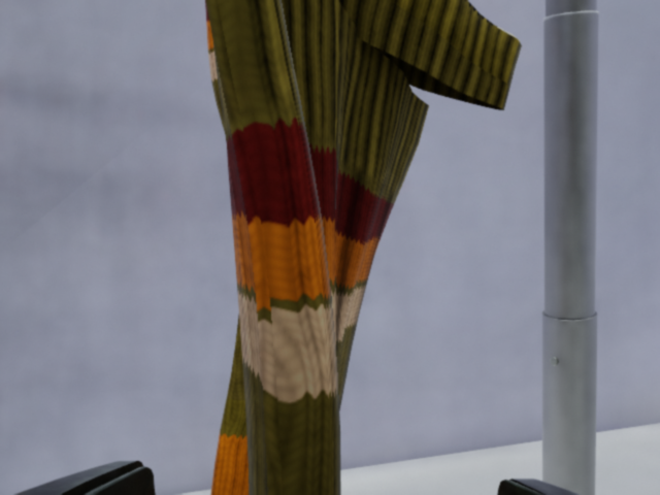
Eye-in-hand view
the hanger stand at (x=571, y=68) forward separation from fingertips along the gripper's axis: 21.8 cm
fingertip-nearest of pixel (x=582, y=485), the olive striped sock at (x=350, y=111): The olive striped sock at (x=350, y=111)
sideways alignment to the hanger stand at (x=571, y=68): Right: 10.1 cm
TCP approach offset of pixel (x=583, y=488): 14.5 cm
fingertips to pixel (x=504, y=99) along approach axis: 3.6 cm
